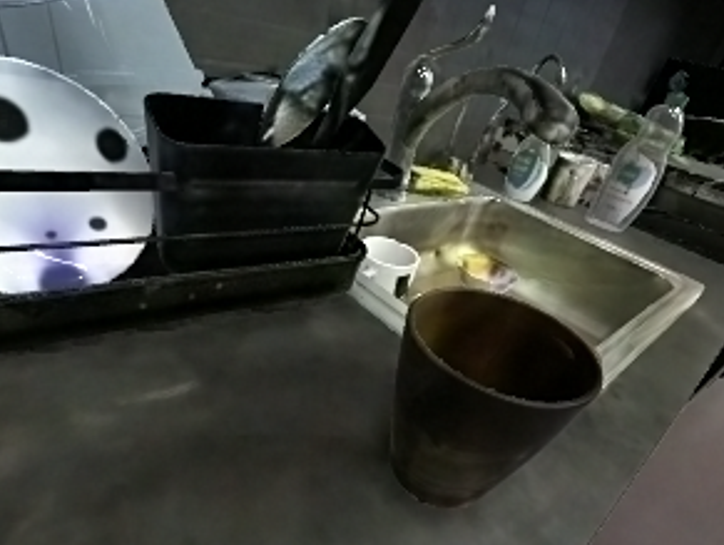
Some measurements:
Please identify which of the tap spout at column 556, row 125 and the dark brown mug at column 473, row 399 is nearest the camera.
The dark brown mug
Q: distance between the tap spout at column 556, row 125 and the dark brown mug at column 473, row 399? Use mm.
About 365 millimeters
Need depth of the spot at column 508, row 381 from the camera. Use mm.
About 246 millimeters
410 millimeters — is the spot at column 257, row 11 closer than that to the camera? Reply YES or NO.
NO
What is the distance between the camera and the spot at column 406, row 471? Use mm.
About 216 millimeters
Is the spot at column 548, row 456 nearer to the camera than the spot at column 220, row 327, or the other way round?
The spot at column 548, row 456
